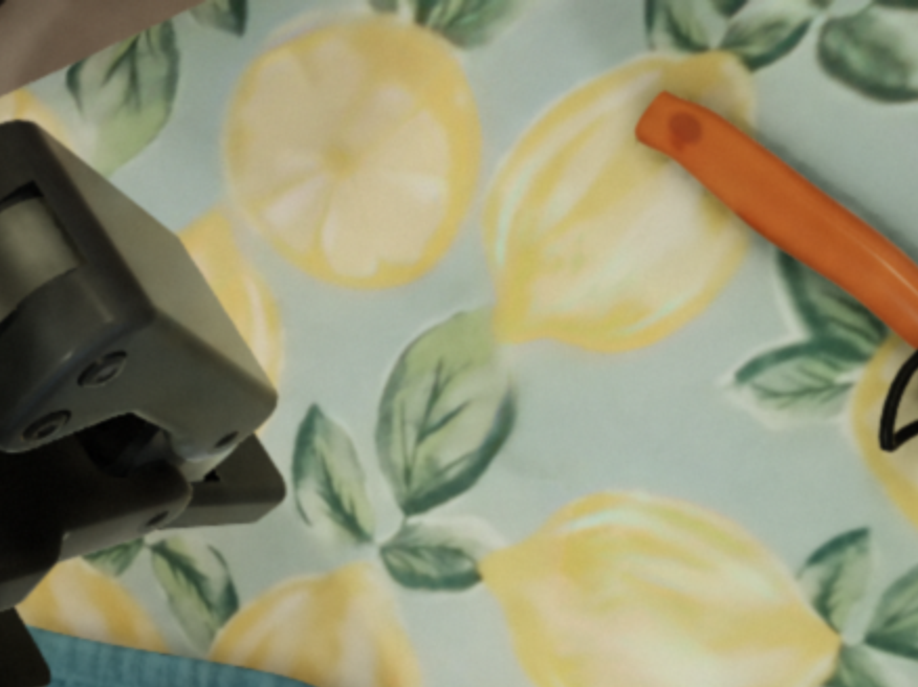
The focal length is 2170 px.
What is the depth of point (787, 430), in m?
0.57
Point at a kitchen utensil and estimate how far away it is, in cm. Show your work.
Pixel: (751, 172)
Edges: (787, 253), (829, 196)
Apparent span = √((829 − 787)² + (253 − 196)²) = 71 px
True span ≈ 1.7 cm
Distance from the camera = focal length × true span ÷ apparent span = 2170 × 1.7 ÷ 71 = 52.0 cm
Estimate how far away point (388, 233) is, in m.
0.61
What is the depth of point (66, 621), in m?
0.67
